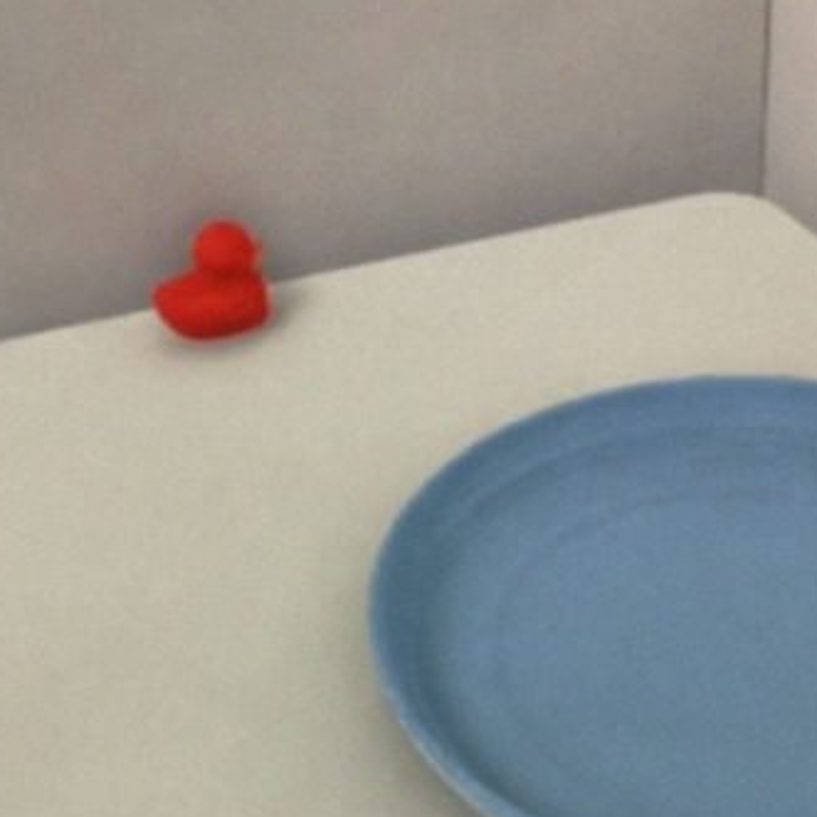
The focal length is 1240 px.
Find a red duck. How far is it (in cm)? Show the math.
Position in the image: (220, 255)
Edge pixels: (183, 337), (260, 239)
Size in pixels = √((260 - 183)² + (337 - 239)²) = 125 px
Physical size ≈ 5.4 cm
Depth = focal length · physical size / size in pixels = 1240 · 5.4 / 125 = 53.6 cm
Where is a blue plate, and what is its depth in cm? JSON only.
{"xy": [642, 546], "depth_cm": 36.9}
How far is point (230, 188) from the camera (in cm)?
55.6
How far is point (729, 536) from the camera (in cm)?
36.7
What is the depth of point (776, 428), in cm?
39.2
